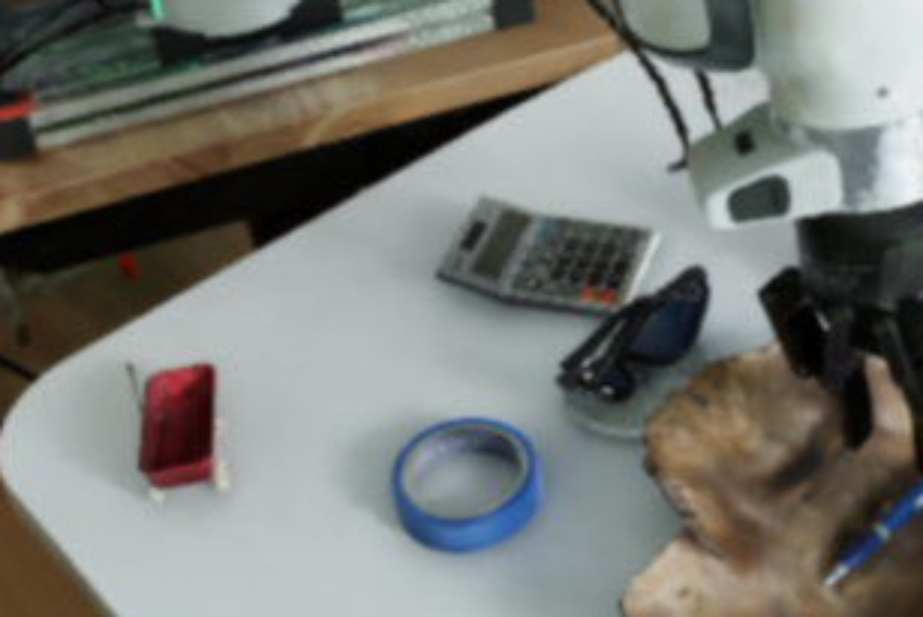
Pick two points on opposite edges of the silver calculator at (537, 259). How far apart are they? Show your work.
True size ≈ 14.1 cm
Edges: (454, 242), (639, 280)
Size in the image = √((639 − 454)² + (280 − 242)²) = 189 px
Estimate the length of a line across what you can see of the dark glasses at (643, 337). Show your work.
True size ≈ 11.8 cm
Edges: (575, 390), (709, 288)
Size in the image = √((709 − 575)² + (390 − 288)²) = 168 px
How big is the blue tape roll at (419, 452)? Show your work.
True size ≈ 9.3 cm
Edges: (391, 486), (541, 486)
Size in the image = 541 − 391 = 150 px
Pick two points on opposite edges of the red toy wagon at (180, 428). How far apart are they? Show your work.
True size ≈ 5.4 cm
Edges: (141, 433), (222, 424)
Size in the image = √((222 − 141)² + (433 − 424)²) = 81 px
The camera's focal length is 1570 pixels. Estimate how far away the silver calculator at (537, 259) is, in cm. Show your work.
Distance = focal length × true size / size in the image = 1570 × 14.1 / 189 = 117.1 cm
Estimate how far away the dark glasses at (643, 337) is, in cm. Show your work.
Distance = focal length × true size / size in the image = 1570 × 11.8 / 168 = 110.3 cm
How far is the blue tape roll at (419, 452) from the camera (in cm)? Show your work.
Distance = focal length × true size / size in the image = 1570 × 9.3 / 150 = 97.3 cm
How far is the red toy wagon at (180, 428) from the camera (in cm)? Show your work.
Distance = focal length × true size / size in the image = 1570 × 5.4 / 81 = 104.7 cm
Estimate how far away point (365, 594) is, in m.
0.944
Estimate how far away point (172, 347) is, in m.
1.168
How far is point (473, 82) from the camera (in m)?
1.403
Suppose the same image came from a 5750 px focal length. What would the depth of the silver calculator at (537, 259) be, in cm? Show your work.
Distance = focal length × true size / size in the image = 5750 × 14.1 / 189 = 429.0 cm
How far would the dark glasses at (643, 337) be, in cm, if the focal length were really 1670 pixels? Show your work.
Distance = focal length × true size / size in the image = 1670 × 11.8 / 168 = 117.3 cm
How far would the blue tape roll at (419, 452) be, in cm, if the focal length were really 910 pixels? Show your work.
Distance = focal length × true size / size in the image = 910 × 9.3 / 150 = 56.4 cm
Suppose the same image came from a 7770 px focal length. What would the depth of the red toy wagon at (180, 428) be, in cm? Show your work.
Distance = focal length × true size / size in the image = 7770 × 5.4 / 81 = 518.0 cm
